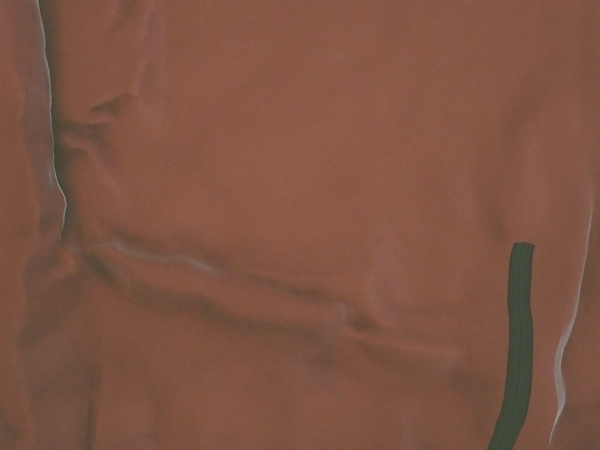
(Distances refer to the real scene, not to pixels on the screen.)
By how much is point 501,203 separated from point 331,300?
0.284 feet

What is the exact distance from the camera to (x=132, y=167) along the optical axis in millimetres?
236

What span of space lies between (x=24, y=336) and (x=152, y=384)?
0.176ft

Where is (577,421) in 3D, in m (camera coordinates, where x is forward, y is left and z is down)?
(0.227, -0.119, 0.084)

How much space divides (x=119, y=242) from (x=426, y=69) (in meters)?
0.157

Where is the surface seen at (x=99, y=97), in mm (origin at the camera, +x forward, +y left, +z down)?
(231, 87, -56)

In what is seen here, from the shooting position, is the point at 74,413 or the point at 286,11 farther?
the point at 286,11

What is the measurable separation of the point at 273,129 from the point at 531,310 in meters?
0.135

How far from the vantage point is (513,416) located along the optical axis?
217mm

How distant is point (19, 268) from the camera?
0.208 meters

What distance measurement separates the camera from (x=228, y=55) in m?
0.239

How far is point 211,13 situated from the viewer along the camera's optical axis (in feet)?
0.794

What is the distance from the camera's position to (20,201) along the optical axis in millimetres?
214

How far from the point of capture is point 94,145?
0.767 feet

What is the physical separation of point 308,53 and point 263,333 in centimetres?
12.5

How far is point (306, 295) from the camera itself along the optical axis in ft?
0.720

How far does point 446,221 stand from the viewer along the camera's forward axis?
23.5 cm

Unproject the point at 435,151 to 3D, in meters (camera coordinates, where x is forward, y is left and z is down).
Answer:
(0.238, -0.061, -0.033)
